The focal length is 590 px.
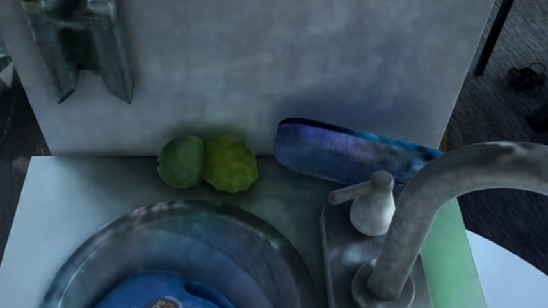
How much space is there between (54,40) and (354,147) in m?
0.182

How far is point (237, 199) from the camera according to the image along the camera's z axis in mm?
407

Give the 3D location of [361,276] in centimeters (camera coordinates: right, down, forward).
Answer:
(5.2, 7.3, 34.5)

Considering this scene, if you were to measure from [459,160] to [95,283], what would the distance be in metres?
0.257

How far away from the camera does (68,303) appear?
0.364 metres

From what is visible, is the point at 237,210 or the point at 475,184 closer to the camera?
the point at 475,184

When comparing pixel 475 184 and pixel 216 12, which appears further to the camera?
pixel 216 12

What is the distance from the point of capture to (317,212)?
402 millimetres

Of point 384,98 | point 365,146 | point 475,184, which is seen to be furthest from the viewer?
point 384,98

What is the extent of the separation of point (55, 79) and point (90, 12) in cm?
5.7

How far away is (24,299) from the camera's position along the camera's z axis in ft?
1.173

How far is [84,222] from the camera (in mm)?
392

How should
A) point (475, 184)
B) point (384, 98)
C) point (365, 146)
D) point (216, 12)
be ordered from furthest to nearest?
point (384, 98)
point (365, 146)
point (216, 12)
point (475, 184)

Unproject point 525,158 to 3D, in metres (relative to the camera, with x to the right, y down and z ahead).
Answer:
(0.099, 0.002, 0.224)

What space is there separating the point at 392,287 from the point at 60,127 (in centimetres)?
24.3

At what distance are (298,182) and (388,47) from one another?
0.118 m

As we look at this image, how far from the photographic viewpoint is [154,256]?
16.23 inches

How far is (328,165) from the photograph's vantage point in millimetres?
385

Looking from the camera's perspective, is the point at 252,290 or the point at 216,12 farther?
the point at 252,290

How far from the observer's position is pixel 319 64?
36.6cm

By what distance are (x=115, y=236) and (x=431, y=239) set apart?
8.22 inches

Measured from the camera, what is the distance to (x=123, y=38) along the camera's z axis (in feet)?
1.124

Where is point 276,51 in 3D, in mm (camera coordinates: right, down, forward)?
(2, -62, 357)
